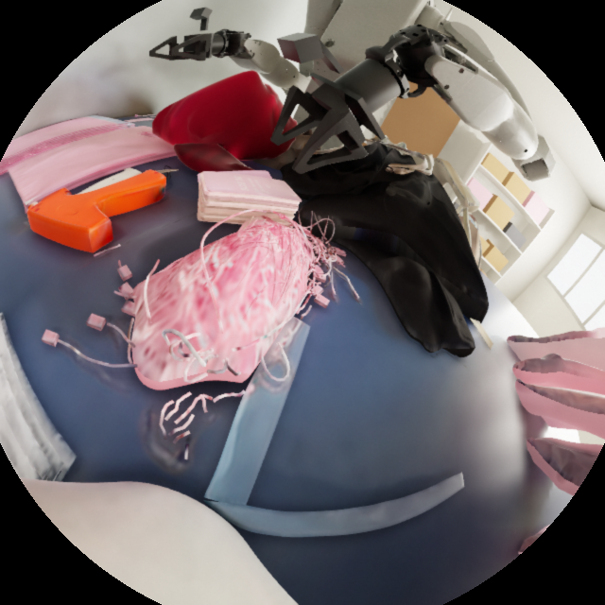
Along the viewing direction, how far away is point (458, 229) in inches?
Answer: Approximately 9.9 inches.
What's the camera depth reading for the pink bag at (112, 143) in inches?
Answer: Somewhere near 7.9 inches.
How far away does point (139, 145) sit from the point where this was shot in inches?
Answer: Roughly 8.6 inches.
